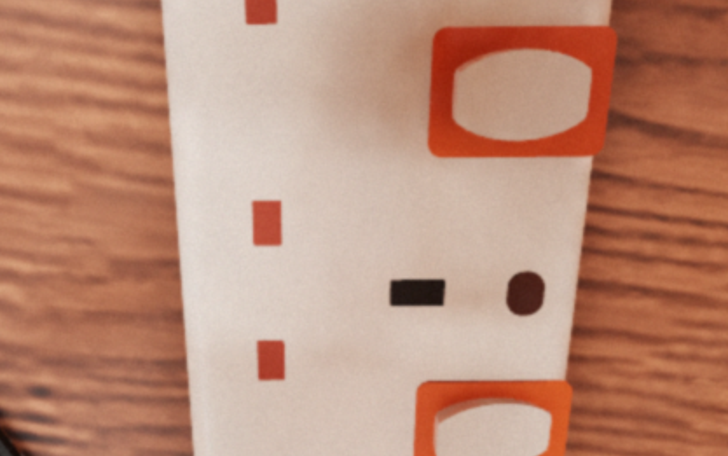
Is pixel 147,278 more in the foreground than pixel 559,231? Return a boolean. False
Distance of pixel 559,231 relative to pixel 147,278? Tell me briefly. Around 3.0 inches.
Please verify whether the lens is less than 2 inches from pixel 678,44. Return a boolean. False
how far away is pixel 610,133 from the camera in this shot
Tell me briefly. Estimated at 6.0 inches.
